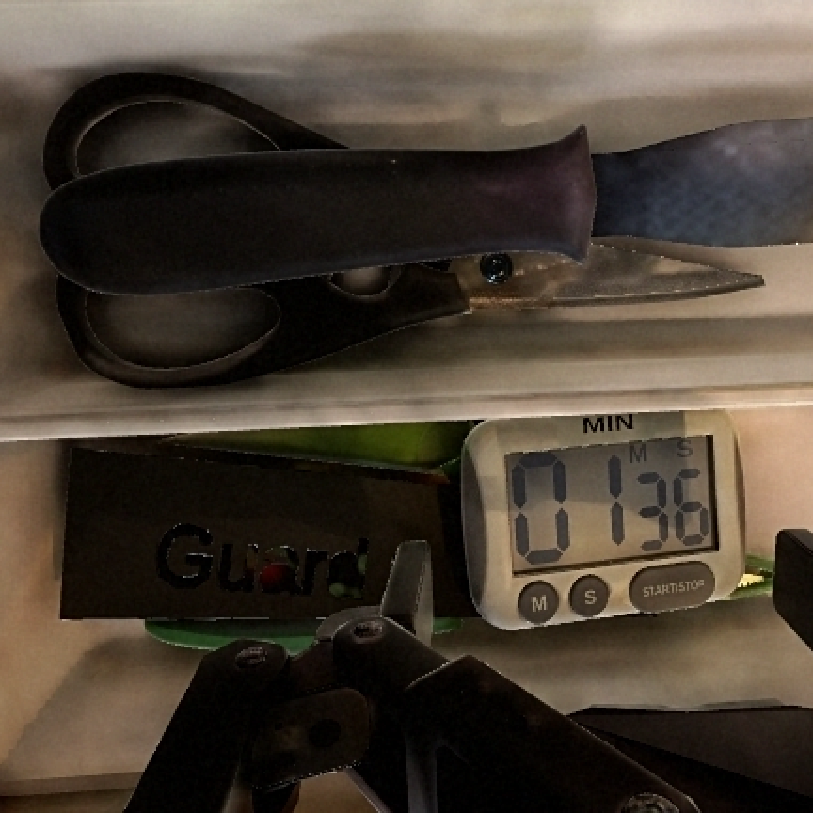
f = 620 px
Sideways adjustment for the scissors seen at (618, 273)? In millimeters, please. right: 11 millimeters
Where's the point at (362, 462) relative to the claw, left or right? left
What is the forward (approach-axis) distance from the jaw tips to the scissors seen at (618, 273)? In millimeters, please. approximately 31 millimeters
